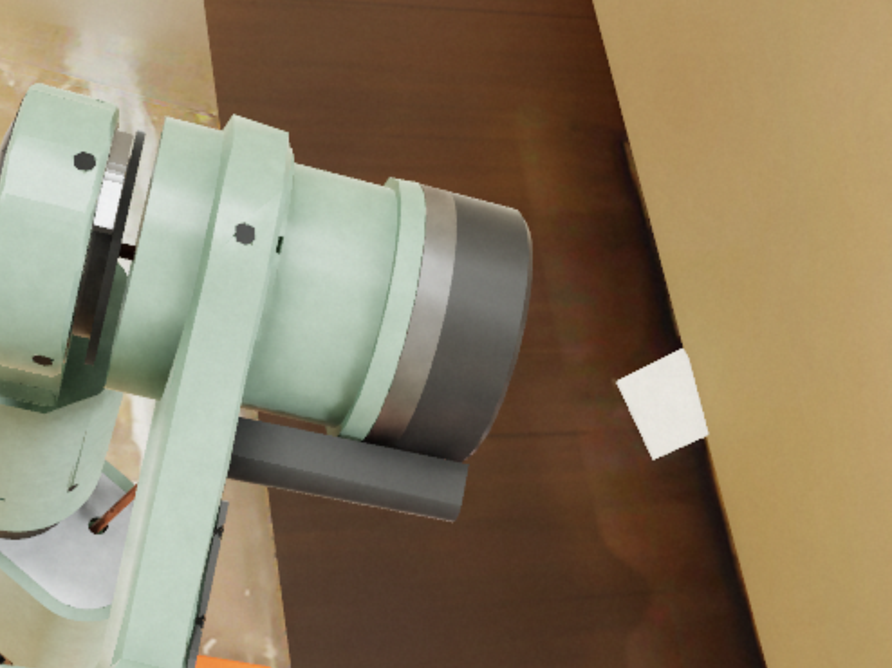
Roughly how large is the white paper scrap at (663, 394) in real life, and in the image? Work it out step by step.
Physical span ≈ 10.3 cm
Edges: (649, 364), (687, 444)
Span in the image = √((687 − 649)² + (444 − 364)²) = 89 px
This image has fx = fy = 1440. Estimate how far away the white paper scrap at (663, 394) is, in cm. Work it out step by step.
Depth = focal length × physical span / span in the image = 1440 × 10.3 / 89 = 166.7 cm
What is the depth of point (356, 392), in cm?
28.5
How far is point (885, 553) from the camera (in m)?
1.425
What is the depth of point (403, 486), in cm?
29.5
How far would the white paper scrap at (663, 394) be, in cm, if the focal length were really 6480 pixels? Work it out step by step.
Depth = focal length × physical span / span in the image = 6480 × 10.3 / 89 = 749.9 cm
